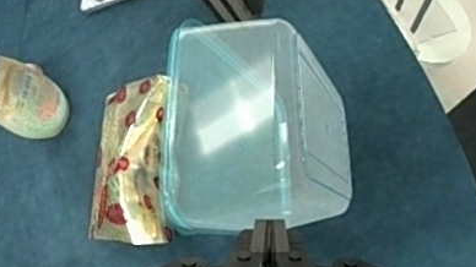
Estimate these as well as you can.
Tell me how the hand must move, in its own frame, to be at the bottle at pixel 43,109. No need to be exact. Answer in a sentence.
Answer: The move that takes the tool tip to the bottle at pixel 43,109, in its own frame, is 0.22 m to the left, 0.06 m up and 0.14 m forward.
Do we move right or left to line up with the spot at 134,60? Answer in a sentence.
Answer: From the hand's current position, the spot at 134,60 is to the left.
Tell me the along-axis distance from the gripper's tips to the spot at 134,60. No need to be exact. Answer in a sentence.
Answer: Only counting the approach direction, the spot at 134,60 is forward of the fingertip plane by 0.20 m.
What's the sideways correction so the jaws line up with the spot at 57,124? No need to be exact. Answer in a sentence.
Answer: The left/right gap between the gripper fingers and the spot at 57,124 measures 0.22 m to the left.
how much further forward from the gripper tips to the spot at 57,124
No need to be exact. Answer in a sentence.
Answer: In the pointing direction, the distance still to close between the jaws and the spot at 57,124 is 0.16 m.
The spot at 57,124 - up or down from the gripper's centerline in the wrist image? Answer in a sentence.
Answer: In the camera picture, the vertical way to aim at the spot at 57,124 is up.
